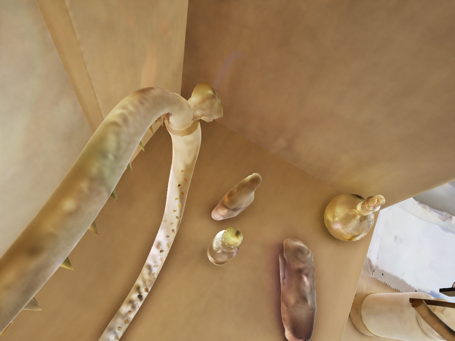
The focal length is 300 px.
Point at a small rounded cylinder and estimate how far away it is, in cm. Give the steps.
Pixel: (229, 241)
Edge pixels: (215, 236), (235, 255)
Size in the image = sqrt((235 - 215)^2 + (255 - 236)^2) = 28 px
Actual size ≈ 2.0 cm
Distance from the camera = focal length * actual size / size in the image = 300 * 2.0 / 28 = 21.4 cm
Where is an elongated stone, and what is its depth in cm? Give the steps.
Pixel: (303, 308)
Edge pixels: (281, 290), (315, 288)
Size in the image = sqrt((315 - 281)^2 + (290 - 288)^2) = 34 px
Actual size ≈ 2.6 cm
Distance from the camera = focal length * actual size / size in the image = 300 * 2.6 / 34 = 22.9 cm
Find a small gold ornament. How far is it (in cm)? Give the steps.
Pixel: (342, 209)
Edge pixels: (353, 240), (355, 194)
Size in the image = sqrt((355 - 353)^2 + (240 - 194)^2) = 46 px
Actual size ≈ 4.1 cm
Distance from the camera = focal length * actual size / size in the image = 300 * 4.1 / 46 = 26.7 cm
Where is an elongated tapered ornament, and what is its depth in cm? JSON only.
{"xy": [230, 206], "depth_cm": 22.7}
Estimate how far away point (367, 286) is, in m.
0.772
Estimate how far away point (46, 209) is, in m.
0.072
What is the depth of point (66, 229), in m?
0.072
